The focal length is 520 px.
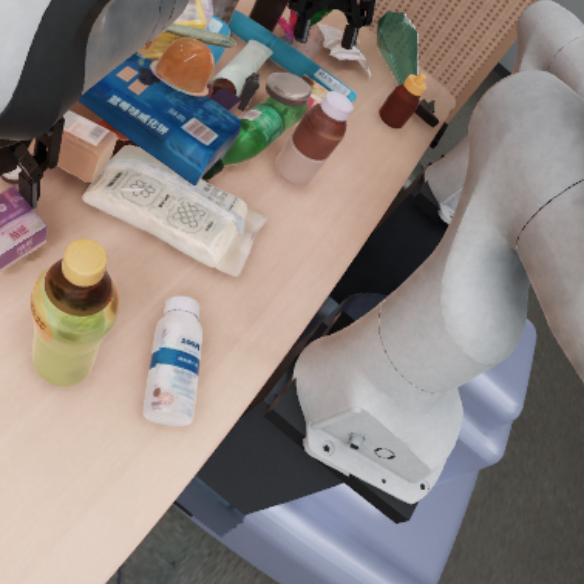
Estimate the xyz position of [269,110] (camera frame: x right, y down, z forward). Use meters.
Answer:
(-0.029, -0.263, 0.719)

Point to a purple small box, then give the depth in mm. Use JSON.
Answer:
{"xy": [8, 226], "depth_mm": 429}

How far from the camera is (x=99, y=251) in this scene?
1.103ft

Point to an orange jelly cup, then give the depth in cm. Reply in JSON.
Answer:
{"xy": [195, 67], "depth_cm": 57.7}

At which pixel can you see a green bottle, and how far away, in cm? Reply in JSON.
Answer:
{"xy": [261, 133], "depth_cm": 69.2}

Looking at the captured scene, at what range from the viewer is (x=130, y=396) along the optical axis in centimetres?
48.3

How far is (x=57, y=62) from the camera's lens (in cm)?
16.8

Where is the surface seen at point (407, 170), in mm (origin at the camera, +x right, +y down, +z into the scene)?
(214, -218, 914)

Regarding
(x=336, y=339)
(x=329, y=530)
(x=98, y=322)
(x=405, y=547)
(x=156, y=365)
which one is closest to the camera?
(x=98, y=322)

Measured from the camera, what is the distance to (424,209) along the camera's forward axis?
2.862ft

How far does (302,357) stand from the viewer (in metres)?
0.572

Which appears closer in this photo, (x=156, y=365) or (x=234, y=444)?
(x=156, y=365)

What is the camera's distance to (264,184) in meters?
0.722

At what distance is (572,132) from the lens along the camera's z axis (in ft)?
0.997

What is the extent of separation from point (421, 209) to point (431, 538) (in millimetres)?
656

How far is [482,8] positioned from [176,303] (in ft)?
4.717

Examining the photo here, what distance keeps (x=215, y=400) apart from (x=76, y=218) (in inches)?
10.27

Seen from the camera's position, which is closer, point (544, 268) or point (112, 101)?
point (544, 268)

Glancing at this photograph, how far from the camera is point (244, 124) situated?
2.227 ft
